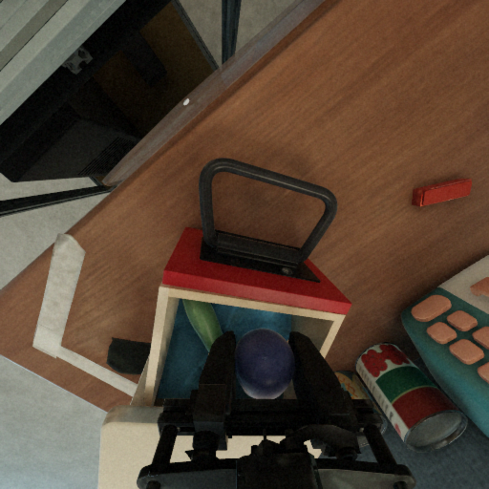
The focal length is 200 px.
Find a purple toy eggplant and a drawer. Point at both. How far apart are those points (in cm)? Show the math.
Purple toy eggplant: at (256, 350), depth ≈ 10.8 cm
Drawer: at (271, 283), depth ≈ 12.5 cm
Gap across the image ≈ 3.4 cm
Depth gap = 12.5 - 10.8 = 1.7 cm
Total distance = sqrt(gap across the image^2 + depth gap^2) = sqrt(3.4^2 + 1.7^2) = 3.8 cm
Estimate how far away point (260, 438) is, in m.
0.135
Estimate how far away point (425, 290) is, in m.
0.241
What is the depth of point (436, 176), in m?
0.193
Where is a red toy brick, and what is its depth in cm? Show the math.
Location: (432, 191)
Edges: (439, 183), (443, 201)
Size in pixels = sqrt((443 - 439)^2 + (201 - 183)^2) = 18 px
Actual size ≈ 1.7 cm
Distance = focal length * actual size / size in pixels = 200 * 1.7 / 18 = 18.9 cm
